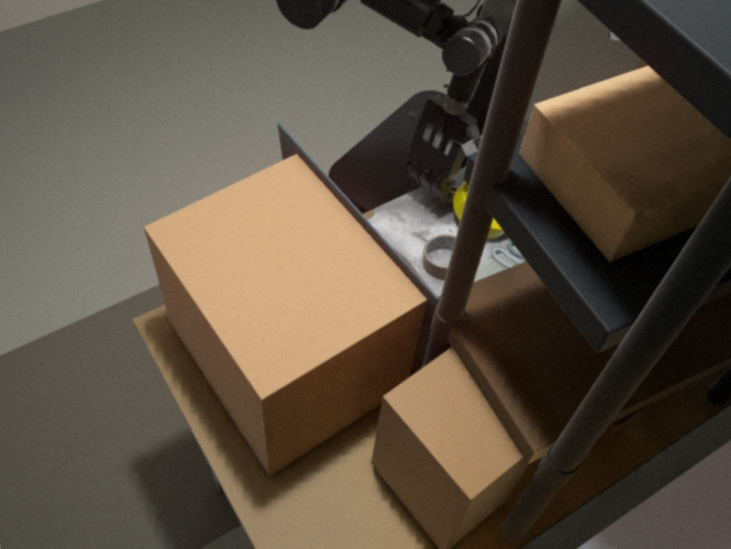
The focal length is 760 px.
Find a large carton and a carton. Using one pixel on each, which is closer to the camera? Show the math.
Large carton: at (323, 299), depth: about 116.8 cm
Carton: at (447, 453), depth: about 106.0 cm
Depths: 106.0 < 116.8
Closer: carton
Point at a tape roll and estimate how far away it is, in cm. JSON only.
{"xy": [430, 244], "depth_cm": 156.7}
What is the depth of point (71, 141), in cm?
279.5
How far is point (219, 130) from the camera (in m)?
2.85
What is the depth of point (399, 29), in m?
3.23
